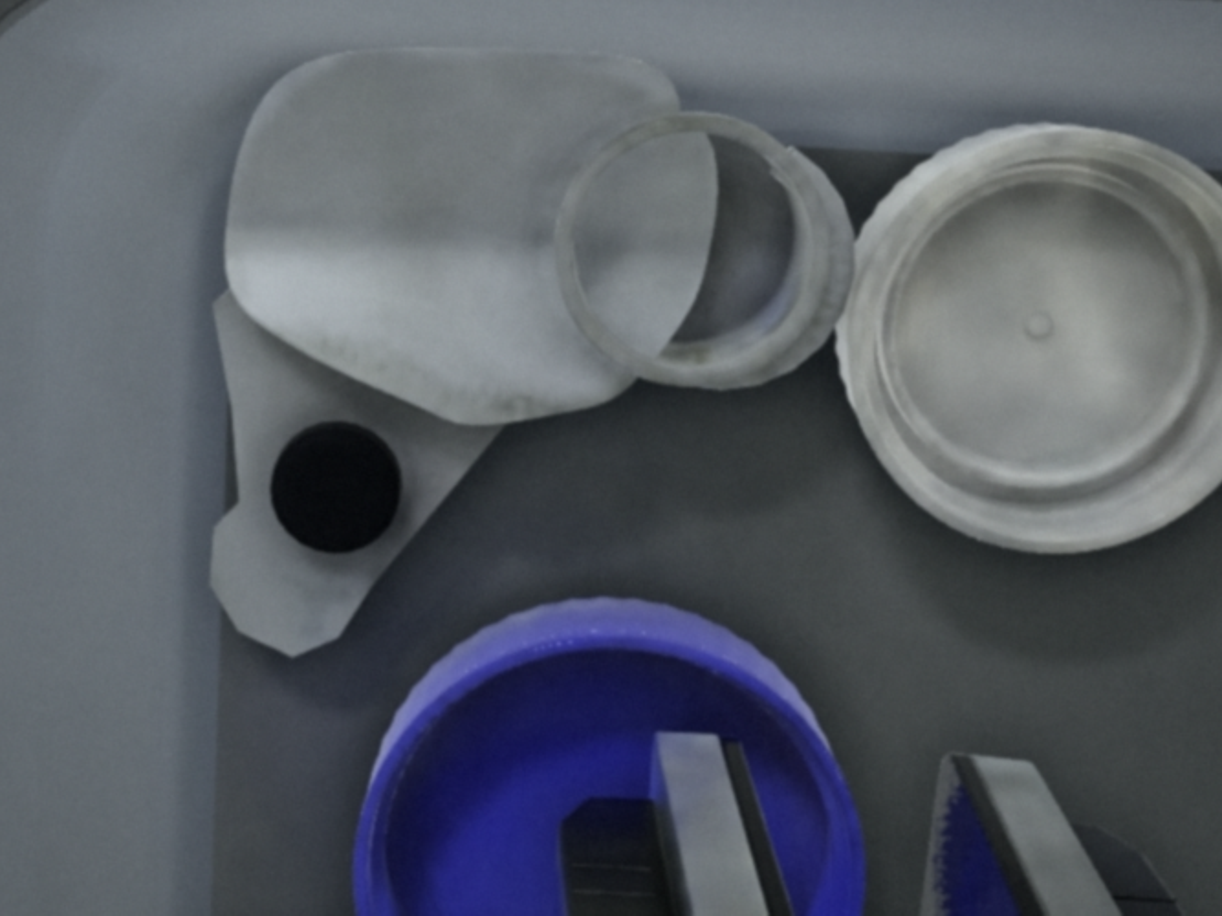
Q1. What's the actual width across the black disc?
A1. 1.0 cm

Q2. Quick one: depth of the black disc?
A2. 16.1 cm

